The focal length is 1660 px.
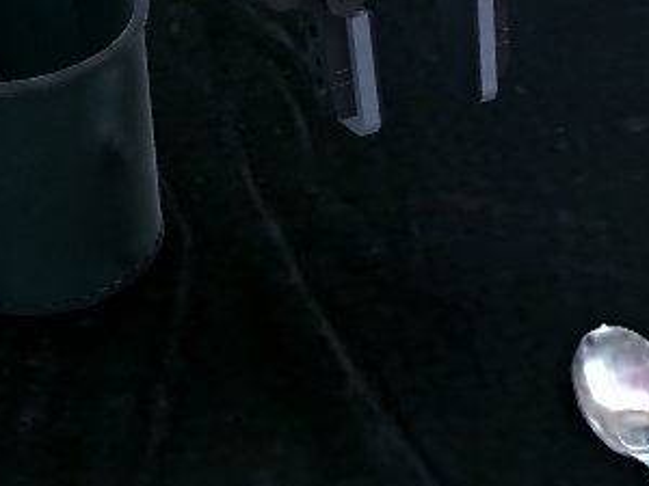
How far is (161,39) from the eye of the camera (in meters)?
0.702

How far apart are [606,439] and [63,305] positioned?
0.188 meters

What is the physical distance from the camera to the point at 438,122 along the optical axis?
656 mm

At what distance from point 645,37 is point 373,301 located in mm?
200

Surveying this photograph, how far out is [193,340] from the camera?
568mm

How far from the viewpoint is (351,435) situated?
534 mm

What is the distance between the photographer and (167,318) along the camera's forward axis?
57.6 cm

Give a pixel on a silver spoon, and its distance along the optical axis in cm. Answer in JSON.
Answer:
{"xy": [617, 368], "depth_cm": 54.2}

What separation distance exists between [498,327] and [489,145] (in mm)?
101

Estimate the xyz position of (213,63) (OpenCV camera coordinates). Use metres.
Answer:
(-0.045, -0.074, 0.688)

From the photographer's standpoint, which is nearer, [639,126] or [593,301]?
[593,301]

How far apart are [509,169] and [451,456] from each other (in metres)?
0.147

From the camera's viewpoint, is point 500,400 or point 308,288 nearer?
point 500,400

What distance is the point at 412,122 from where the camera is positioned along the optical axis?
0.656 m

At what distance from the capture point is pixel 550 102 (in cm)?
66.4

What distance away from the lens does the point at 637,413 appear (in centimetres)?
53.4

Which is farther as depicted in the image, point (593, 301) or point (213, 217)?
point (213, 217)

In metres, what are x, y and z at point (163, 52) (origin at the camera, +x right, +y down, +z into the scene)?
(-0.066, -0.078, 0.694)
